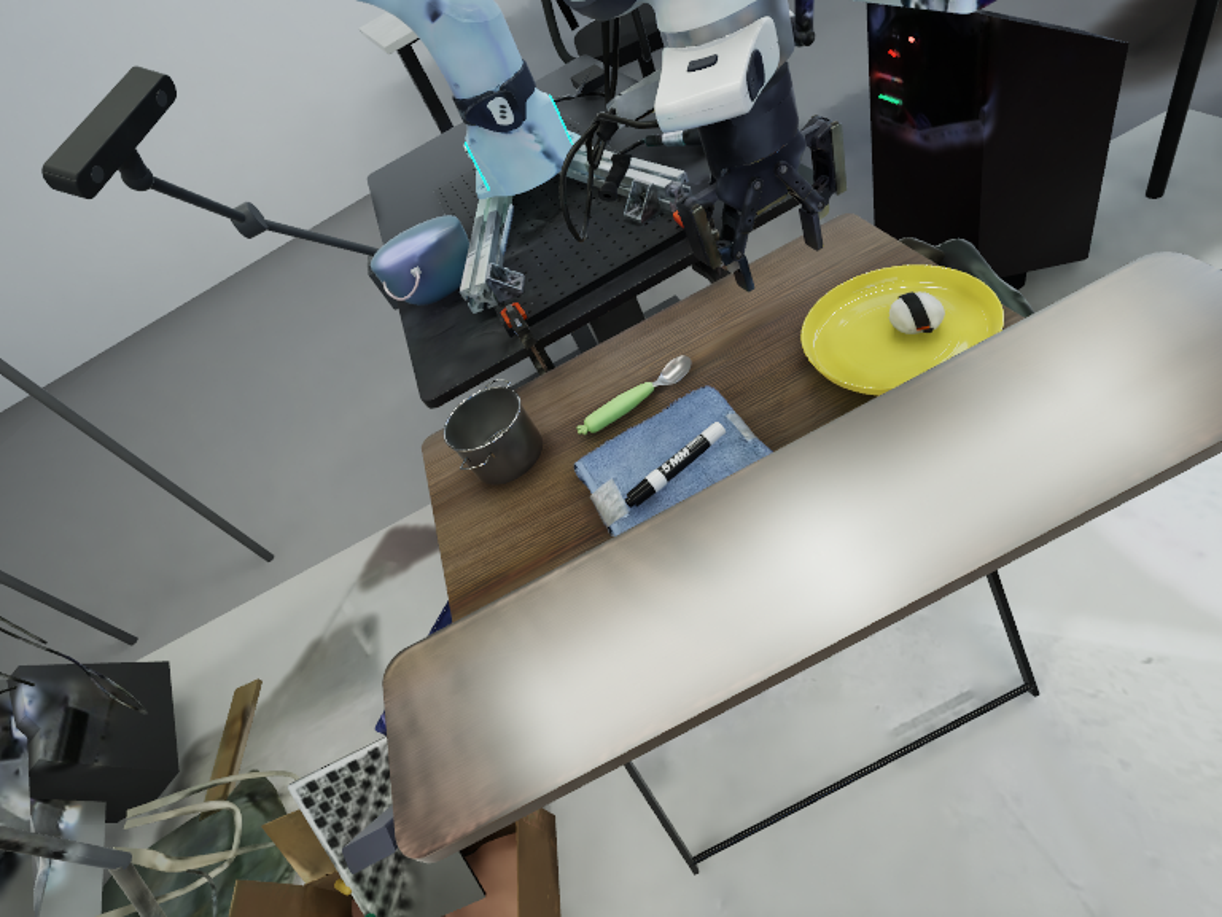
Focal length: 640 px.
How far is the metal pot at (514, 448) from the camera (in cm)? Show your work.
Real size ~ 11.3 cm
Edges: (469, 396), (516, 479)
Size in the image = sqrt((516 - 469)**2 + (479 - 396)**2) = 95 px
Depth = focal length * real size / size in the image = 640 * 11.3 / 95 = 76.1 cm
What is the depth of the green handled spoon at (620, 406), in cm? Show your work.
Real size ~ 15.3 cm
Edges: (579, 434), (690, 360)
Size in the image = sqrt((690 - 579)**2 + (434 - 360)**2) = 133 px
Depth = focal length * real size / size in the image = 640 * 15.3 / 133 = 73.6 cm
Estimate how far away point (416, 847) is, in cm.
37.3
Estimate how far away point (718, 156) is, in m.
0.498
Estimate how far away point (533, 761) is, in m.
0.381
